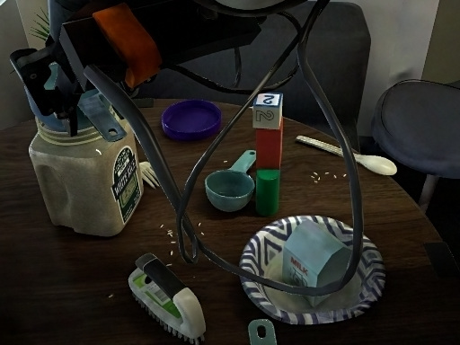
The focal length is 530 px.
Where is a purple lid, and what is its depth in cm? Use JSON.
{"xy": [202, 125], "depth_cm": 82.9}
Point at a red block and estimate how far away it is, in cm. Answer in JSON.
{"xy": [266, 144], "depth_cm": 62.5}
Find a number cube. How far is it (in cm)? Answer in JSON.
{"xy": [263, 110], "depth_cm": 59.6}
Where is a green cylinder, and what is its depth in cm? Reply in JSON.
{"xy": [264, 200], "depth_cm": 65.5}
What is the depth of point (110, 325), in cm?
55.4
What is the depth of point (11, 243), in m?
0.65
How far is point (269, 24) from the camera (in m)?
1.86
